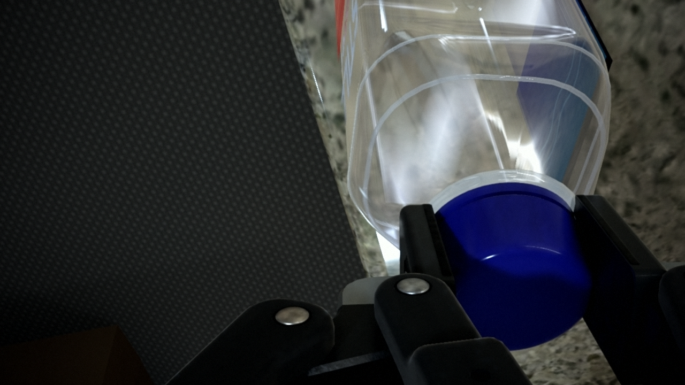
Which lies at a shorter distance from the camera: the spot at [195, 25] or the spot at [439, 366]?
the spot at [439, 366]
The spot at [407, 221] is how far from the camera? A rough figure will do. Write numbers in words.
sixteen centimetres
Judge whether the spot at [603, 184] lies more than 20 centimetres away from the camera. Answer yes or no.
yes
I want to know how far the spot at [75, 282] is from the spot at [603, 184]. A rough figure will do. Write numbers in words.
one hundred fifty-seven centimetres
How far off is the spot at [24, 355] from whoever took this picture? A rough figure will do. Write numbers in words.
one hundred eighty-five centimetres
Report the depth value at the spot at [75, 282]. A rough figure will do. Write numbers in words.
one hundred seventy-six centimetres
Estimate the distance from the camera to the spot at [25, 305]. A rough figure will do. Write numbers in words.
one hundred eighty centimetres
